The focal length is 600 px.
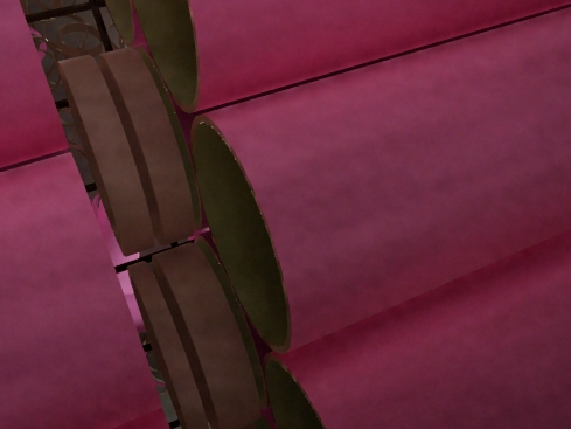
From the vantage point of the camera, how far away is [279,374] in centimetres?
15.0

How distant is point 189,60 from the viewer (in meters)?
0.146

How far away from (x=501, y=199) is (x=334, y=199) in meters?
0.036

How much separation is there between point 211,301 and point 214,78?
2.26 inches

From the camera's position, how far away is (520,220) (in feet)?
0.405

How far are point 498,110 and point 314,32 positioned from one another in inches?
1.55

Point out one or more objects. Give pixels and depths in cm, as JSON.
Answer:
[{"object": "brown grooved block", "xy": [133, 228], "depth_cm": 14.5}]

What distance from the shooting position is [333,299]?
11.0cm

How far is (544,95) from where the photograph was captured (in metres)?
0.122

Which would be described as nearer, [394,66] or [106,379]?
[106,379]

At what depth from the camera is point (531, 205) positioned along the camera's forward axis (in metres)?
0.123

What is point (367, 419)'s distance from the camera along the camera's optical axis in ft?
0.369

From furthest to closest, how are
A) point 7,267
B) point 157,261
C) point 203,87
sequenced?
point 157,261 → point 203,87 → point 7,267

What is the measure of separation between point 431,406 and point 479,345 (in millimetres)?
17

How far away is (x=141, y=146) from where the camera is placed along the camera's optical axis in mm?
138

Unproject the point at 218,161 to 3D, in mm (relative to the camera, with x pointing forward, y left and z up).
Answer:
(145, 16, 13)

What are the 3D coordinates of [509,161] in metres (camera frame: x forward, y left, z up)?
(0.118, -0.044, 0.010)

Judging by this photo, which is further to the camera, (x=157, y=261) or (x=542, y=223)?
(x=157, y=261)
